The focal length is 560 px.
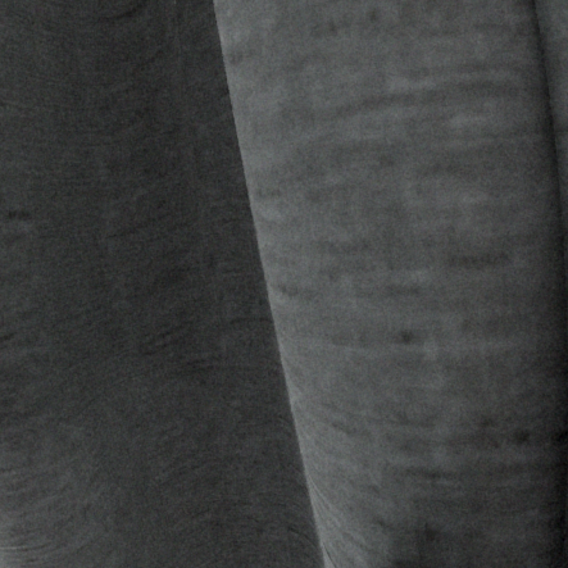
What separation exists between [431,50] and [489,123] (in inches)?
0.51

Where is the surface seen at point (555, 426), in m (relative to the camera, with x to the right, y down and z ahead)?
(0.043, 0.021, 0.080)

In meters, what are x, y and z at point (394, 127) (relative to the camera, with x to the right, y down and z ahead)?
(0.015, -0.022, 0.077)

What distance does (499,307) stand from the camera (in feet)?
0.253

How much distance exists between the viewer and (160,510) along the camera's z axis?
229mm

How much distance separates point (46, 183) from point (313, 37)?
0.457 feet

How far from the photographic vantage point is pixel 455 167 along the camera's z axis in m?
0.075

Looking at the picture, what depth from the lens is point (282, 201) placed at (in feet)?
0.318

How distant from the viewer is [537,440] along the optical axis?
8.0 centimetres

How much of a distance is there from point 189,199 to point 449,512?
0.167 metres

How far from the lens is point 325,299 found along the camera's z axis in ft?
0.305

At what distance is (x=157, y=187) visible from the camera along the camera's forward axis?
0.225 metres

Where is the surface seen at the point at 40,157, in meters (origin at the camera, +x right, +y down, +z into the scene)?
(-0.086, -0.048, 0.186)

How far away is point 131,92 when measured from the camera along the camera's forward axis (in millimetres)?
220

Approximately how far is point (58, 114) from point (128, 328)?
9.0 centimetres

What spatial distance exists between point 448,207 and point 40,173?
0.156 m

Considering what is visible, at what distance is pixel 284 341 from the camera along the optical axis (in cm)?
11.8
